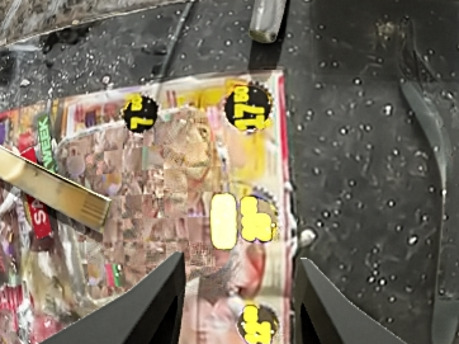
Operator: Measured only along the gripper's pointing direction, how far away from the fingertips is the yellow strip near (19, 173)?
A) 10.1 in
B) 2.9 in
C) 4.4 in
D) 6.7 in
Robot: C) 4.4 in
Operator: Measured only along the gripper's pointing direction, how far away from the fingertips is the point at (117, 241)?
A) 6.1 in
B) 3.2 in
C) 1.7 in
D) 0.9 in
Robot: B) 3.2 in
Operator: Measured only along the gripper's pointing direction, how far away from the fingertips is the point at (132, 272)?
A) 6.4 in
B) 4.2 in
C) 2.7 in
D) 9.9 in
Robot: C) 2.7 in
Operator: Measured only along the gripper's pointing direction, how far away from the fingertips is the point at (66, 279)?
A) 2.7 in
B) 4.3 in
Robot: A) 2.7 in
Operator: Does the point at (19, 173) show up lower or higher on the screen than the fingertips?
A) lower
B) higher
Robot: B) higher
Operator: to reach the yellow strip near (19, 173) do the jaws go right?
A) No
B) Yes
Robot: A) No
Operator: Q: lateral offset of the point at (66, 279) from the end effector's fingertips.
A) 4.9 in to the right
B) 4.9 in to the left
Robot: B) 4.9 in to the left
